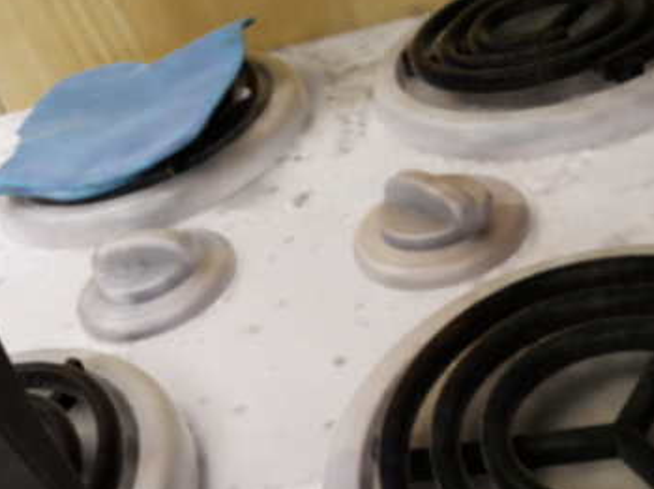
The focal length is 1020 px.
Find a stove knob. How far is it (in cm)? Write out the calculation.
Location: (135, 276)
Endpoints: (95, 277), (200, 251)
Apparent span = sqrt((200 - 95)**2 + (277 - 251)**2) = 108 px
Physical span ~ 3.5 cm
Distance from the camera = focal length * physical span / apparent span = 1020 * 3.5 / 108 = 33.1 cm
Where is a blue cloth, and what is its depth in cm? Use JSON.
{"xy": [85, 147], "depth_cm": 38.5}
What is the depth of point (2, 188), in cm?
38.4
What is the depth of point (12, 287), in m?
0.363
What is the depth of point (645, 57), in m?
0.333
